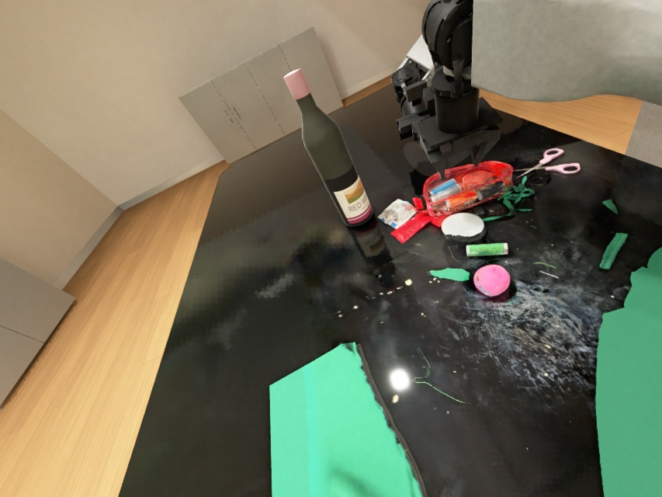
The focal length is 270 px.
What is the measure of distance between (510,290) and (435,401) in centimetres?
17.7

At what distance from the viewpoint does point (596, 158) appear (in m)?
0.431

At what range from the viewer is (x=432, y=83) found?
13.72 inches

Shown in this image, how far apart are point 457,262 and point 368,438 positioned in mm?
274

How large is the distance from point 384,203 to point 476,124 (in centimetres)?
25.5

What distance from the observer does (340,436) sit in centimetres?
31.6

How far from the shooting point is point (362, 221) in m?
0.570

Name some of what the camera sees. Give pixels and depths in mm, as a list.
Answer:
- green offcut strip [610, 255]: 317 mm
- pink ball [497, 278]: 333 mm
- dark wine bottle [359, 211]: 554 mm
- white printed sachet [404, 209]: 545 mm
- white round disc [462, 227]: 447 mm

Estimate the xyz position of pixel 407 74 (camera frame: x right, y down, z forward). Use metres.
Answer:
(0.186, -0.412, 0.628)

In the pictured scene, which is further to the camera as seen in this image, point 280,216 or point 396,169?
point 280,216

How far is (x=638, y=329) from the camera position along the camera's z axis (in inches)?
10.08

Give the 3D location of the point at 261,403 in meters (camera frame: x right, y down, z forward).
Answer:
(-0.096, 0.222, 0.398)

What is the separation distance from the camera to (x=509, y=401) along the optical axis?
272mm

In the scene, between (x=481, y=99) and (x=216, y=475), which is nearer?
(x=216, y=475)

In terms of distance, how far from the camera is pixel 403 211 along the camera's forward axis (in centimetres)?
54.2

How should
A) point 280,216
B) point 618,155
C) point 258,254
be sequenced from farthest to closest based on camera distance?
point 280,216
point 258,254
point 618,155

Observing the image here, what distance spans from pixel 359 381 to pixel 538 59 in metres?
0.388

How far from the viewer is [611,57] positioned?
0.615ft
